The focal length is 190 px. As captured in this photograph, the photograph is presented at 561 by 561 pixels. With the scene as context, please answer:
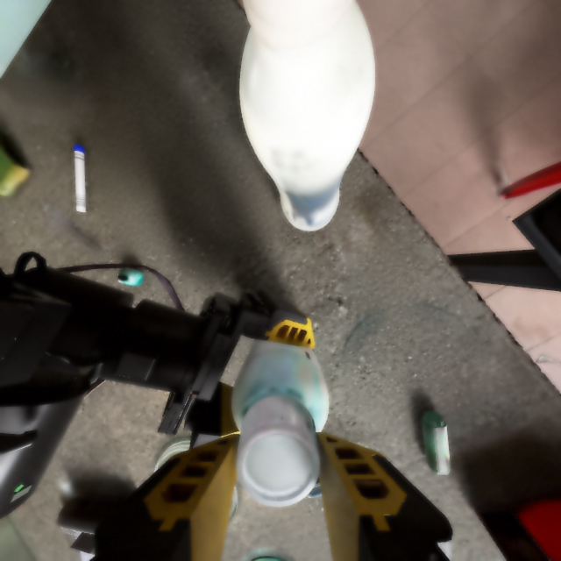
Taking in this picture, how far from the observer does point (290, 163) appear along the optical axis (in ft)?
0.297

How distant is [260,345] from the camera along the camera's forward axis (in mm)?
173

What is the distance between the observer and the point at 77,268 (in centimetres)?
14.6

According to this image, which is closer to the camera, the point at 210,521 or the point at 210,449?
the point at 210,521

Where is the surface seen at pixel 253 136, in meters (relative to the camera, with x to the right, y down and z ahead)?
(-0.012, -0.065, 0.088)

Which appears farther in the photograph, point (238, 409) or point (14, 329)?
point (238, 409)

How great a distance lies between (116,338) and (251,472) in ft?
0.344

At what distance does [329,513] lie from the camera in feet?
0.284

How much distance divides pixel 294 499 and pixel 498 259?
1.507 feet

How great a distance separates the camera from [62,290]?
0.113 metres

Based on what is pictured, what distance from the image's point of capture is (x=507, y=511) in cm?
24.7

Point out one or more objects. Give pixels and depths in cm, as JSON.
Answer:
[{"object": "small green cylinder", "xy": [438, 456], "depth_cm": 23.9}, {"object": "white marker pen", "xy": [80, 165], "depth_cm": 30.2}, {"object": "red plastic chair", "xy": [527, 183], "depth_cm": 74.4}]

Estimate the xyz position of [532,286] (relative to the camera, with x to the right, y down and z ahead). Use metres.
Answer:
(0.373, 0.008, 0.288)

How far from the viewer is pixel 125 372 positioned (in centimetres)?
11.1

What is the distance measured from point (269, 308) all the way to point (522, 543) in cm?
40.3

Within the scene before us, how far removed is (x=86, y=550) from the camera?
1.039ft

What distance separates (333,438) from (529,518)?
361 millimetres

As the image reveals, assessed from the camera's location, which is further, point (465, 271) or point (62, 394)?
point (465, 271)
